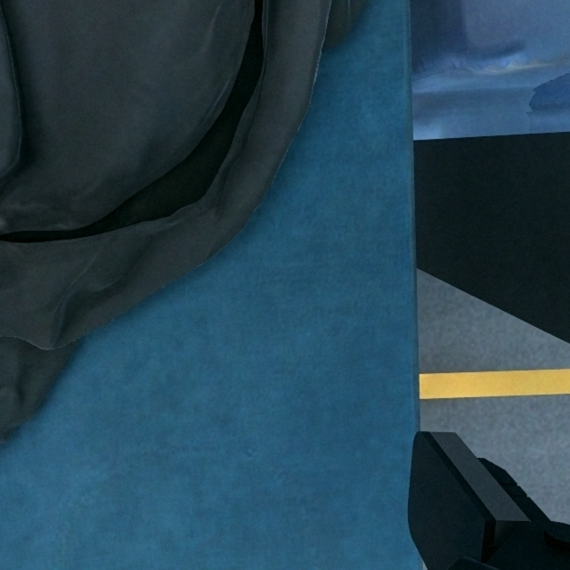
**Question:** What left-right and up-down translation of the end effector aligns it with pixel (x=129, y=11), leaving depth alone? Tell me briefly.
**Answer:** To aim the arm at pixel (x=129, y=11), jog it 3.7 cm left and 12.8 cm up.

**Question:** sideways move needed to align with pixel (x=4, y=84)? Tell me briefly.
**Answer:** Taken left-right from the claw, pixel (x=4, y=84) is located 10.5 cm left.

**Question:** Camera distance of pixel (x=129, y=11)? Tell me briefly.
**Answer:** Pixel (x=129, y=11) sits 36.5 cm from the camera.

**Question:** How far are the fingers' ends from pixel (x=92, y=128)? Tell me briefly.
**Answer:** The gap between the jaw tips and pixel (x=92, y=128) is about 27.1 cm.

